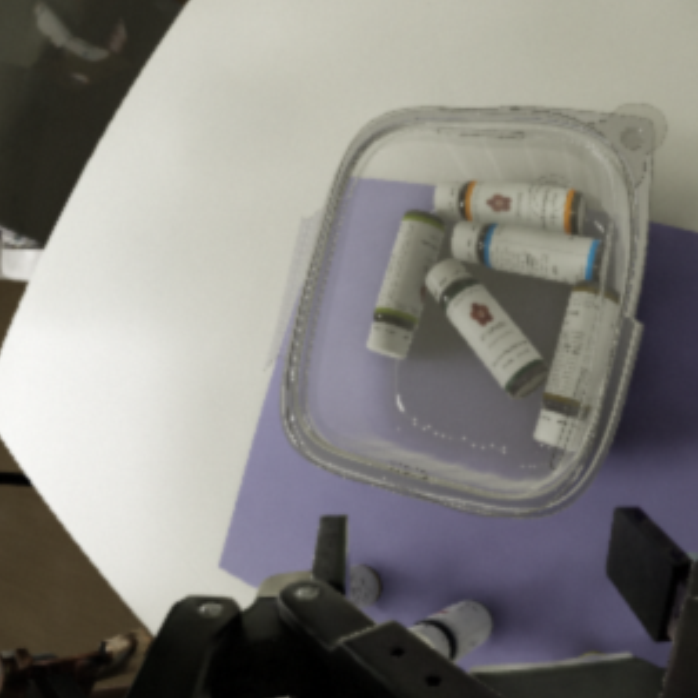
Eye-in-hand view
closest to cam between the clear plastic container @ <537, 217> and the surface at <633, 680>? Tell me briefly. I'd say the surface at <633, 680>.
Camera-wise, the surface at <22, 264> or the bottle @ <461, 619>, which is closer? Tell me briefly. I'd say the bottle @ <461, 619>.
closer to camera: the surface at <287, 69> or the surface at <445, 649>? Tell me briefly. The nearer one is the surface at <445, 649>.
